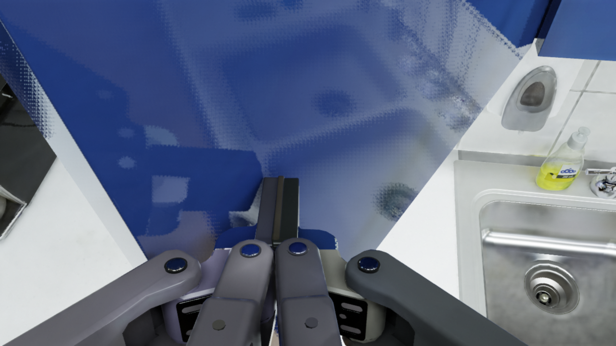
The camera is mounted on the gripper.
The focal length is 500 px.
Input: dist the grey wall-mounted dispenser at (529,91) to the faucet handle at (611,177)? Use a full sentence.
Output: Measured in 3D, the distance from the grey wall-mounted dispenser at (529,91) to the faucet handle at (611,177) is 0.338 m.
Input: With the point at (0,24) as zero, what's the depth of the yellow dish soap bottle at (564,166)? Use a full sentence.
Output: Compared with the point at (0,24), the yellow dish soap bottle at (564,166) is farther from the lens by 0.931 m.
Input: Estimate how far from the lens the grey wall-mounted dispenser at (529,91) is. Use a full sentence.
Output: The estimated depth of the grey wall-mounted dispenser at (529,91) from the camera is 0.859 m.
